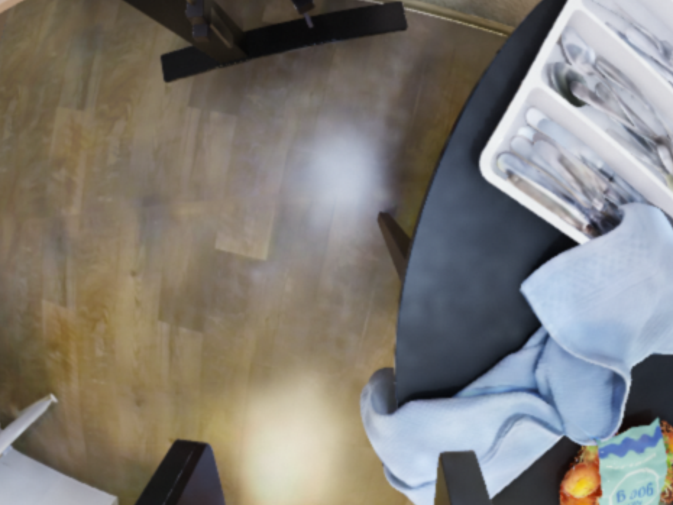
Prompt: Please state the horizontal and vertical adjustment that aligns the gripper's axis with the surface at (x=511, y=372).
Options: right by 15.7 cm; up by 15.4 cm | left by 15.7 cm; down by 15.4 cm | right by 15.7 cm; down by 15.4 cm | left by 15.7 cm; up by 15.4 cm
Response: right by 15.7 cm; down by 15.4 cm

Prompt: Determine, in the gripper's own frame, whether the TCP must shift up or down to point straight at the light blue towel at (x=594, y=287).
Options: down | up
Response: down

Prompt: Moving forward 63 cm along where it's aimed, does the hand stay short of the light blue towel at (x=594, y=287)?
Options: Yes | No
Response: No

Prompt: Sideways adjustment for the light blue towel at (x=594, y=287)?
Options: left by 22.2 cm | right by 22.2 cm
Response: right by 22.2 cm

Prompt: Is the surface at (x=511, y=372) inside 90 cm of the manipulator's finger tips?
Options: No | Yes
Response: Yes

